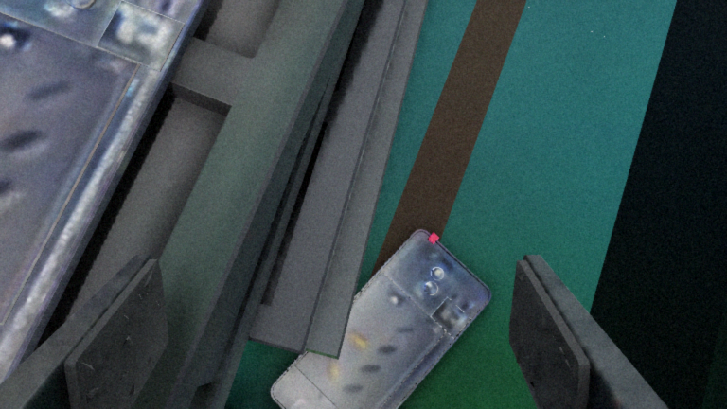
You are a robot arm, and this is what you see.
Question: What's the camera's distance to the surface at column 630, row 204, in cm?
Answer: 44.9cm

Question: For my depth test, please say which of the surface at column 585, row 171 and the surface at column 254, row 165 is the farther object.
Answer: the surface at column 585, row 171

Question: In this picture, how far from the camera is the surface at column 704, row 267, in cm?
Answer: 44.1cm

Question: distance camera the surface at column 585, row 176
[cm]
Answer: 45.2cm

